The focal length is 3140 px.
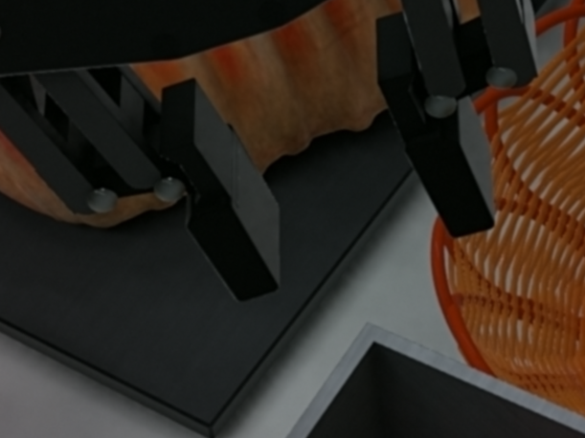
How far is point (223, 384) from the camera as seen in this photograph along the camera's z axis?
74.8 cm

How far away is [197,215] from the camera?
0.473m

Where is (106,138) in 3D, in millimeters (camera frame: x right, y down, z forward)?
(-27, -12, 456)

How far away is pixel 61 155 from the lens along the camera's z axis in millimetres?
458

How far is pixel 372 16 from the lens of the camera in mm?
772

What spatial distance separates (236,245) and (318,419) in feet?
0.456

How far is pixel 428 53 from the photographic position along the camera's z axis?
17.48 inches

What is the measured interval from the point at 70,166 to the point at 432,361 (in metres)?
0.163

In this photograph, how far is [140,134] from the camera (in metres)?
0.459

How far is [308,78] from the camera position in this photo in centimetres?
77.3

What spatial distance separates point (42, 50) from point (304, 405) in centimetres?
32.5

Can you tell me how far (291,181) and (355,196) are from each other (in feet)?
0.056

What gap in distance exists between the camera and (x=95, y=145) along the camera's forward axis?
0.457 m

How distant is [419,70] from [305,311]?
312 millimetres

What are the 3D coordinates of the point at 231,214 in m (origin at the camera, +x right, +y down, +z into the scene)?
(-0.009, -0.001, 0.463)

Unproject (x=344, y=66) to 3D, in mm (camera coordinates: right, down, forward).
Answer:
(13, -38, 772)

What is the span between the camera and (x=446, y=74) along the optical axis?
17.59 inches
